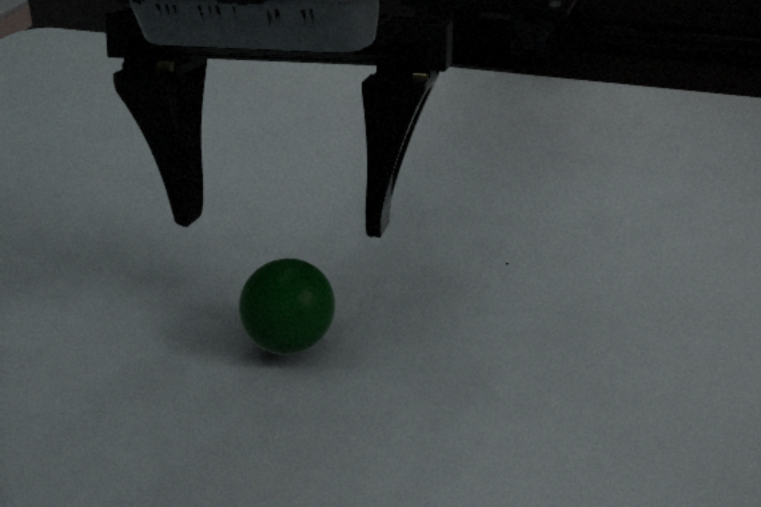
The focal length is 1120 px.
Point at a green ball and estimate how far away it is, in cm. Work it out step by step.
Location: (271, 299)
Edges: (239, 306), (335, 306)
Apparent span = 335 - 239 = 96 px
Real span ~ 4.2 cm
Distance = focal length * real span / apparent span = 1120 * 4.2 / 96 = 49.0 cm
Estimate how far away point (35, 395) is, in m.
0.48
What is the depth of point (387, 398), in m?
0.48
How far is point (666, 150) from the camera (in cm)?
68.7
